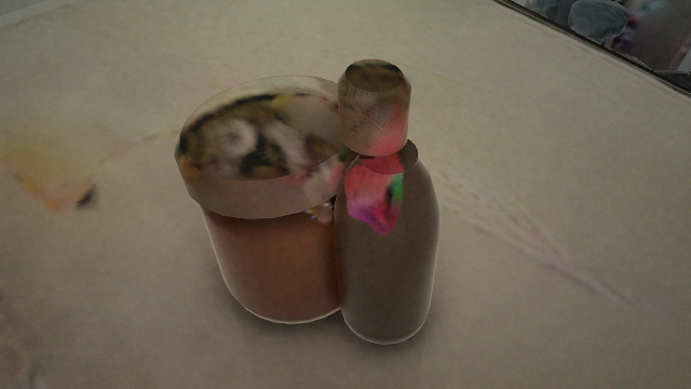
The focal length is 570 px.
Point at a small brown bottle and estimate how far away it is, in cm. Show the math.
Pixel: (378, 264)
Edge pixels: (334, 242), (439, 242)
Size in the image = 439 - 334 = 105 px
Physical size ≈ 3.8 cm
Distance from the camera = focal length * physical size / size in the image = 570 * 3.8 / 105 = 20.6 cm
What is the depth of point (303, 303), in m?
0.23
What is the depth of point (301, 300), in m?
0.23
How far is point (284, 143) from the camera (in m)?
0.19
